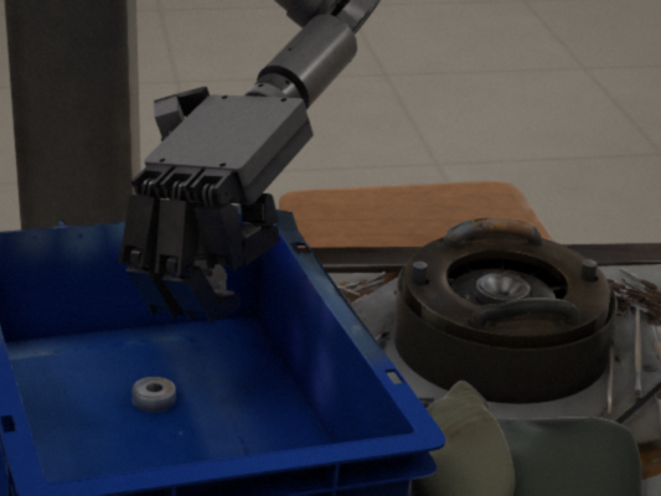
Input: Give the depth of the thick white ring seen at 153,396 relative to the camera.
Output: 1212 mm
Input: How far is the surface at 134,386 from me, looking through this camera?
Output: 1224 mm
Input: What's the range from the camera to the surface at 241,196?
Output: 1087 mm
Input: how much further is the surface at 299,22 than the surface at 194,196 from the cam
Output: 192 mm
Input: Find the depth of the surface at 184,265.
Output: 1082 mm
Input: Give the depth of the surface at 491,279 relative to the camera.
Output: 1349 mm
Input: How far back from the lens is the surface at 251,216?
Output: 1124 mm
